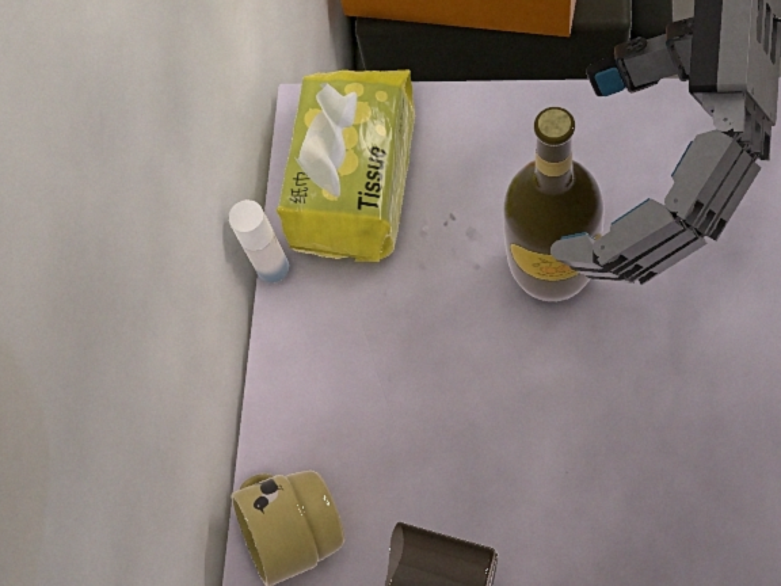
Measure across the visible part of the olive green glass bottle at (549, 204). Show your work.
Real size ≈ 8.1 cm
Endpoints: (503, 204), (603, 204)
Size in pixels = 603 - 503 = 100 px
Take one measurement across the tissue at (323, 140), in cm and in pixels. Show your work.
Real size ≈ 8.7 cm
Endpoints: (315, 183), (334, 88)
Size in pixels = √((334 - 315)² + (183 - 88)²) = 97 px
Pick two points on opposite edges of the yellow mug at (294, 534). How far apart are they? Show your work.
Real size ≈ 8.6 cm
Endpoints: (271, 475), (308, 569)
Size in pixels = √((308 - 271)² + (569 - 475)²) = 101 px
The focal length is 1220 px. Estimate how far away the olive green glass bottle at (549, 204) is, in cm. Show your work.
Distance = focal length × real size / size in pixels = 1220 × 8.1 / 100 = 98.8 cm
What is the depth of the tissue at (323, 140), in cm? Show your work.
Distance = focal length × real size / size in pixels = 1220 × 8.7 / 97 = 109.4 cm
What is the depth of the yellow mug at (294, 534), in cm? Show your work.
Distance = focal length × real size / size in pixels = 1220 × 8.6 / 101 = 103.9 cm
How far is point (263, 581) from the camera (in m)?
1.046
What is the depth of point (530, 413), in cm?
109.6
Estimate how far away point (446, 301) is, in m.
1.148
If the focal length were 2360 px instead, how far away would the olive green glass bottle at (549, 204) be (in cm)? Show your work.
Distance = focal length × real size / size in pixels = 2360 × 8.1 / 100 = 191.2 cm
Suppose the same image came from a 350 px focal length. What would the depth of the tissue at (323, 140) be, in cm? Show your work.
Distance = focal length × real size / size in pixels = 350 × 8.7 / 97 = 31.4 cm
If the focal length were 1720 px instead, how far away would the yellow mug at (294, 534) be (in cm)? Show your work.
Distance = focal length × real size / size in pixels = 1720 × 8.6 / 101 = 146.5 cm
